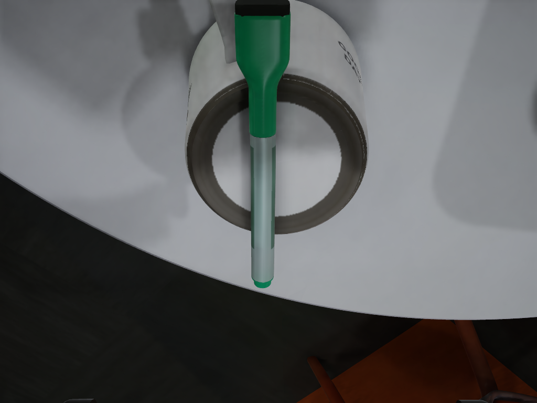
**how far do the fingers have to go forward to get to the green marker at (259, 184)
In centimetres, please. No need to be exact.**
about 8 centimetres

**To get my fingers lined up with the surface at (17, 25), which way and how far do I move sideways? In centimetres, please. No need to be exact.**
13 centimetres left

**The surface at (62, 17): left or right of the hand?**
left

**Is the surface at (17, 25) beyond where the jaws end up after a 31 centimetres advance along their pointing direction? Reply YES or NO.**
NO

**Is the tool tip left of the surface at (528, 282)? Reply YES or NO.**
YES

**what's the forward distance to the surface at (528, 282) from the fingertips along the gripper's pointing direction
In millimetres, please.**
about 181 millimetres

